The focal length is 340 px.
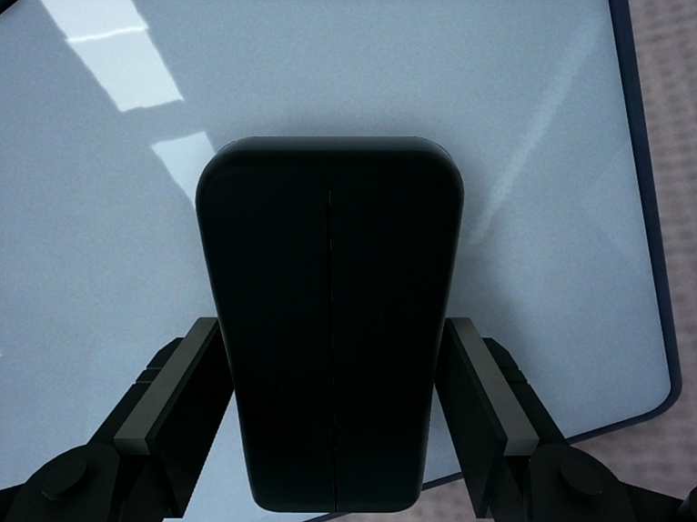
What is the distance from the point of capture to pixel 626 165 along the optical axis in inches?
3.85

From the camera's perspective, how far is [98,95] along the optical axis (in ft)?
0.30

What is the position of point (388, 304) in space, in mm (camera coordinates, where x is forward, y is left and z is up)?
(68, -8, -9)

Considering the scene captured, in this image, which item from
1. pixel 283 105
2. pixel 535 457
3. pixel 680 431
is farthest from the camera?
pixel 680 431

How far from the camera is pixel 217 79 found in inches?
3.50

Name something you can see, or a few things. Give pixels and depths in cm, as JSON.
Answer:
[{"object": "black box", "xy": [285, 253], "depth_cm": 6.5}]

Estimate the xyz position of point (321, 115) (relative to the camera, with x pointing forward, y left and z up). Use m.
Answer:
(0.092, 0.007, 0.040)

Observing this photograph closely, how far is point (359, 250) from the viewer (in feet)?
0.21

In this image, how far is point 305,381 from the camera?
0.08m

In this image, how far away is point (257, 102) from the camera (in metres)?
0.09

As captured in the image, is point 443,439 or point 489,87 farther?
point 443,439

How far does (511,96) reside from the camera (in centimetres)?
9.1

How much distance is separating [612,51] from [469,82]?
0.04 metres

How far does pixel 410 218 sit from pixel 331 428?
0.185 feet

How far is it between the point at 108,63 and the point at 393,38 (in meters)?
0.07

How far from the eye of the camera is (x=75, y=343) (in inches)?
4.89

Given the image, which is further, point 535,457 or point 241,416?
point 241,416

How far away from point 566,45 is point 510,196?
0.04 m
